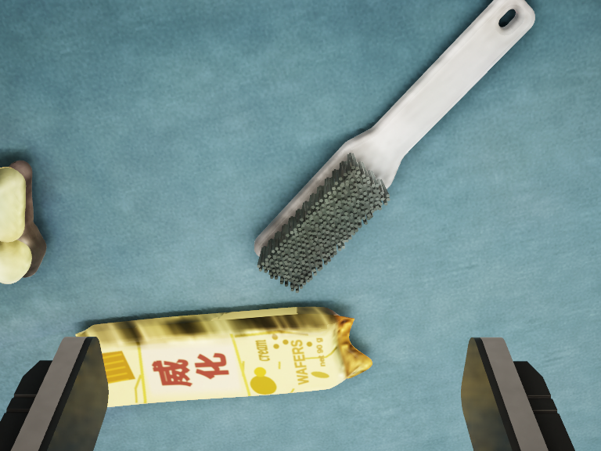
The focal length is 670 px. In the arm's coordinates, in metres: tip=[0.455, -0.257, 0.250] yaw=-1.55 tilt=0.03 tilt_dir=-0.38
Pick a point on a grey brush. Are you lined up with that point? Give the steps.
Grey brush: pixel (308, 233)
Spot straight below the gripper: (287, 71)
Error right in the picture ≈ 0.010 m
Error up in the picture ≈ -0.086 m
Picture right, in the arm's axes = (cos(yaw), sin(yaw)) = (cos(-1.55), sin(-1.55)) = (0.021, -1.000)
Picture up, in the arm's axes = (-sin(yaw), cos(yaw)) = (1.000, 0.021)
Move = error right × picture right + error up × picture up = 0.010 × (0.021, -1.000) + (-0.086) × (1.000, 0.021) = (-0.086, -0.012) m
Target = tip + move = (0.455, -0.257) + (-0.086, -0.012) = (0.369, -0.269) m
Distance to move = √((-0.086)² + (-0.012)²) = 0.087 m
Lined up (within 0.02 m)? 0.087 ≥ 0.02, so no
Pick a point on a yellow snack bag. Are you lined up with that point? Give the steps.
Yellow snack bag: pixel (297, 336)
Spot straight below the gripper: (287, 71)
Error right in the picture ≈ 0.004 m
Error up in the picture ≈ -0.166 m
Picture right, in the arm's axes = (cos(yaw), sin(yaw)) = (cos(-1.55), sin(-1.55)) = (0.021, -1.000)
Picture up, in the arm's axes = (-sin(yaw), cos(yaw)) = (1.000, 0.021)
Move = error right × picture right + error up × picture up = 0.004 × (0.021, -1.000) + (-0.166) × (1.000, 0.021) = (-0.166, -0.007) m
Target = tip + move = (0.455, -0.257) + (-0.166, -0.007) = (0.289, -0.264) m
Distance to move = √((-0.166)² + (-0.007)²) = 0.166 m
Lined up (within 0.02 m)? 0.166 ≥ 0.02, so no
